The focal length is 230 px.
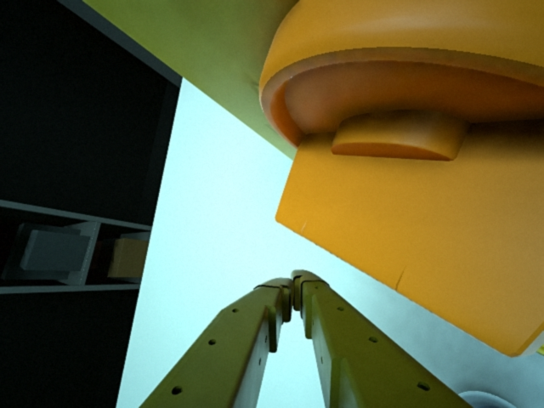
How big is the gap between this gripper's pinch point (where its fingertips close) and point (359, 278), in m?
0.182

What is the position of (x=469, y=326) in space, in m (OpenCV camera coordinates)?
(0.033, 0.021, 0.038)

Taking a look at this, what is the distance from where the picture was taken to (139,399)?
0.382 meters

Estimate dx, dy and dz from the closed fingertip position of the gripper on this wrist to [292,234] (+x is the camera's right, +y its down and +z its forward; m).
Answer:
(0.033, 0.012, 0.207)

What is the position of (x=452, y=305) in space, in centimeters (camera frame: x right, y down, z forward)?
(3.3, 1.8, 4.1)

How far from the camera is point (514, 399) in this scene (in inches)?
5.95

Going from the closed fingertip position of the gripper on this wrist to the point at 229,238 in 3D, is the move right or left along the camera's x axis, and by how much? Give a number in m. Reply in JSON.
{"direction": "left", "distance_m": 0.058}

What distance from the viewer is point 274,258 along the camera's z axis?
0.961 feet

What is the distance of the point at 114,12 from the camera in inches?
3.03

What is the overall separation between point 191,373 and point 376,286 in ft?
0.711

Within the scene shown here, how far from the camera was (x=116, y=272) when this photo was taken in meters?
1.486

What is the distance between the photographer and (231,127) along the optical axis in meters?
0.423

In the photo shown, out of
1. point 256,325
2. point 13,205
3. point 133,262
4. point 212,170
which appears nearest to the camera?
point 256,325

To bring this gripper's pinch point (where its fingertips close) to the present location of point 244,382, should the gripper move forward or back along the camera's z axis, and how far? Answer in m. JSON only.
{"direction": "back", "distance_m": 0.041}

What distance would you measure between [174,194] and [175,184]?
2.2 centimetres

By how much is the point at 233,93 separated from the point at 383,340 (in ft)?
0.337

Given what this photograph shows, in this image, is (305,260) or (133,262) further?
(133,262)

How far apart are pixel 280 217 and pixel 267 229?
8.73 inches

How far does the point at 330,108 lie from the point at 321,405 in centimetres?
27.1

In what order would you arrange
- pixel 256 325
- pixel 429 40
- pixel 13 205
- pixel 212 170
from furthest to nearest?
pixel 13 205
pixel 212 170
pixel 256 325
pixel 429 40

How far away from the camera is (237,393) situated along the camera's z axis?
0.115 feet

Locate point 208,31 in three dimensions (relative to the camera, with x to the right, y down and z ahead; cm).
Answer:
(-1.8, -4.9, 6.4)

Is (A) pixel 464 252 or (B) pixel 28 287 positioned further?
(B) pixel 28 287

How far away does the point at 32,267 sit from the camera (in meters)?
1.192

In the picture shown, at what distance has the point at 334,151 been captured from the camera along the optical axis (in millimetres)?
74

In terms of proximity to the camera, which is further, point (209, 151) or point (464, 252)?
point (209, 151)

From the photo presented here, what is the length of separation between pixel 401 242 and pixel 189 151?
50.5 centimetres
